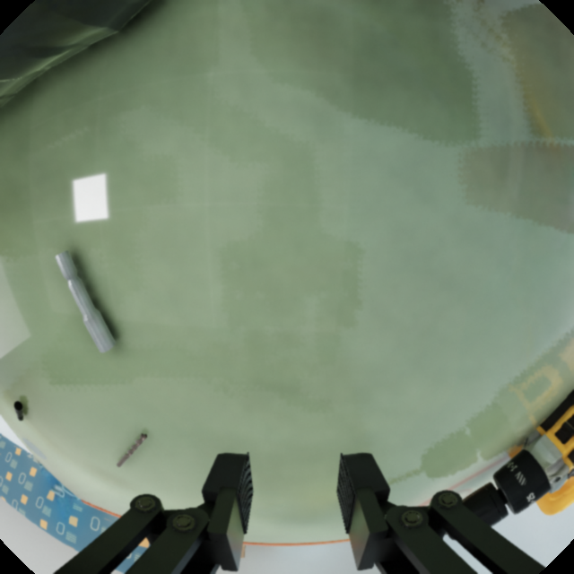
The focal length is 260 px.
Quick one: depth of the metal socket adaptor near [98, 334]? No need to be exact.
7 cm.
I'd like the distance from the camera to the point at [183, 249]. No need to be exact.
7 cm.
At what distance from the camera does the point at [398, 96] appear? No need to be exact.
5 cm.
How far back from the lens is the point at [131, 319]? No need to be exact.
8 cm.
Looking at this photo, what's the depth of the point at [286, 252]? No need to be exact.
7 cm.
